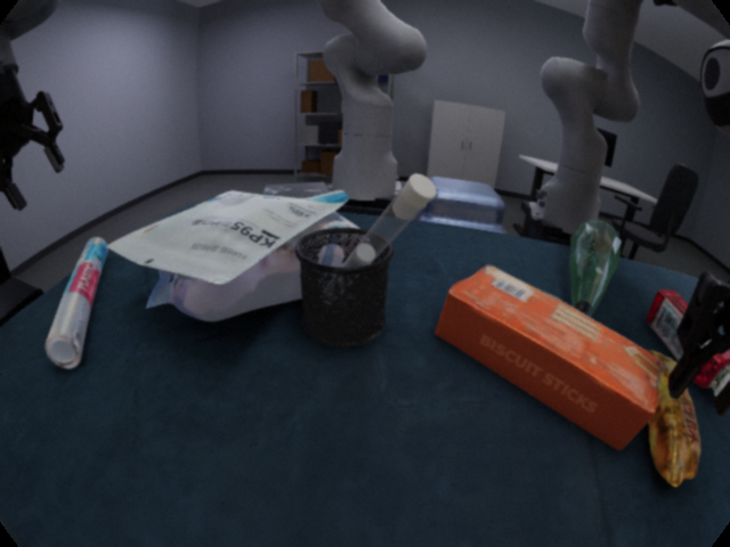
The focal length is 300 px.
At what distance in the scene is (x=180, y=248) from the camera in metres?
0.239

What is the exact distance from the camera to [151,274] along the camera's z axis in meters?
0.373

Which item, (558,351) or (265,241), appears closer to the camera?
(558,351)

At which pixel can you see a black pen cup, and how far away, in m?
[361,323], 0.273 m

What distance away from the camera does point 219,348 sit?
0.872ft

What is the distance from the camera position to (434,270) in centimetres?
41.9

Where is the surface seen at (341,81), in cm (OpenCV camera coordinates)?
(-5.0, -40.7, 55.6)

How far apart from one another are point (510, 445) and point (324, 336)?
0.189m

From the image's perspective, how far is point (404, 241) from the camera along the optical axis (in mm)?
503

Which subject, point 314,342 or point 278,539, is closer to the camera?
point 278,539

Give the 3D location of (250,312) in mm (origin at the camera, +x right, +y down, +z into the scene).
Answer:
(-126, 43, 317)

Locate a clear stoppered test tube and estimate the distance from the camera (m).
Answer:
[372, 241], 0.217 m

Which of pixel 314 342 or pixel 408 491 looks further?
pixel 314 342

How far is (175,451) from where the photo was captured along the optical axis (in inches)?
6.52

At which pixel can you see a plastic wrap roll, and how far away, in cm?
[61,350], 20.3 cm

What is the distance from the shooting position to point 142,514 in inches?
4.56

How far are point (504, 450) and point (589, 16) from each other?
2.405ft

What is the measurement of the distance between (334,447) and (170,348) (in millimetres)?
192

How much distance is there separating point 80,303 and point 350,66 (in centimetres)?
63.1

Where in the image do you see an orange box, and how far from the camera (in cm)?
(504, 337), 23.9 cm

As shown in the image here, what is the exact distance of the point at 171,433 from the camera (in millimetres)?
178
